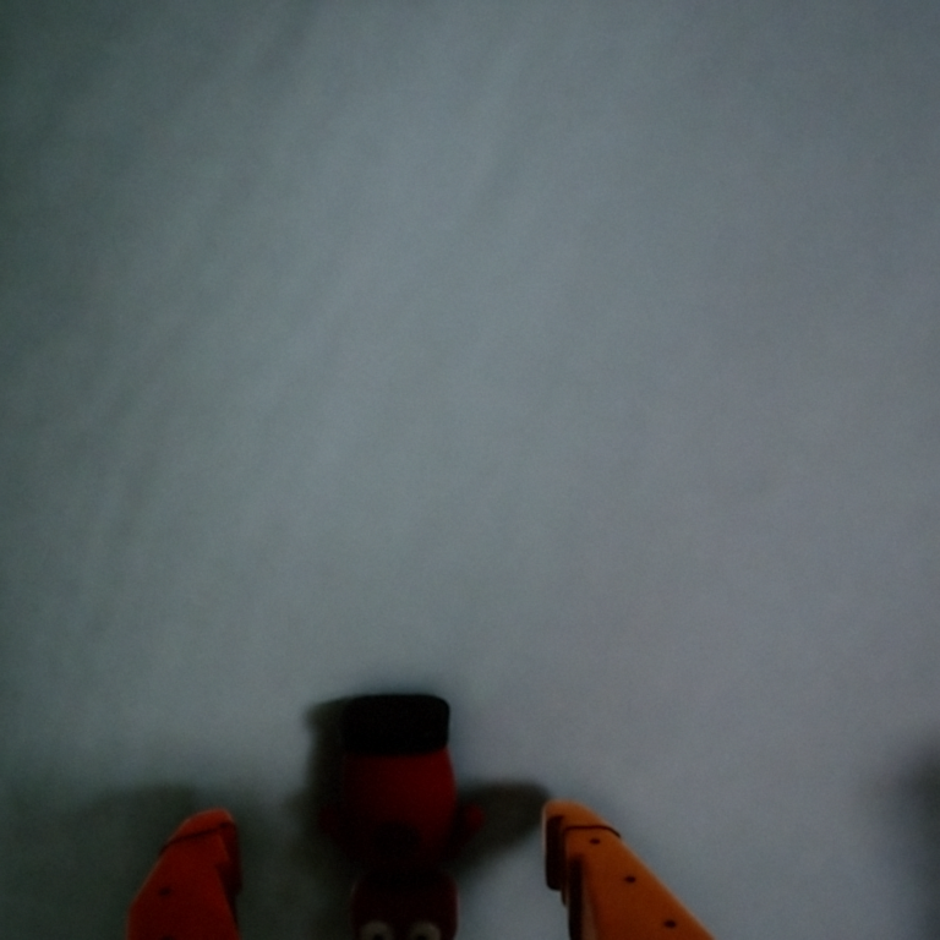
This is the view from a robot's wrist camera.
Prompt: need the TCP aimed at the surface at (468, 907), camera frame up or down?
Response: down

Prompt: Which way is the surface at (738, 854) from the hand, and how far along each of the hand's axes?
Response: 1.8 inches to the right / 0.4 inches down / 0.2 inches forward

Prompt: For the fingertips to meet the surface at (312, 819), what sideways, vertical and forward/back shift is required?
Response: 1.0 inches to the left / 0.2 inches down / 0.3 inches forward

